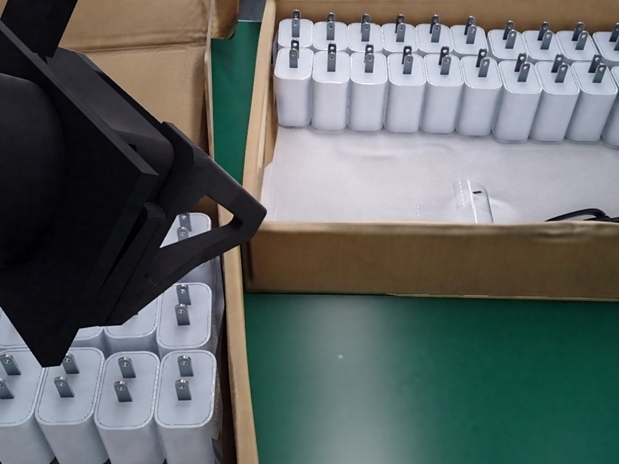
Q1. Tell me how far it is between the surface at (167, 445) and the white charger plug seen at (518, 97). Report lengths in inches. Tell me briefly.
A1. My estimate is 13.2 inches.

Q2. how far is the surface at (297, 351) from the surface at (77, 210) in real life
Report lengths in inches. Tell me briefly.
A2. approx 9.0 inches

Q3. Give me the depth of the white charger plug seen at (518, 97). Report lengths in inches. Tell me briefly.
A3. Roughly 19.8 inches.

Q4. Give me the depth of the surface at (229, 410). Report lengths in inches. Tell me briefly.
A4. Approximately 14.7 inches.

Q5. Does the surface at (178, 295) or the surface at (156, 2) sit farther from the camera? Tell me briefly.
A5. That would be the surface at (156, 2).

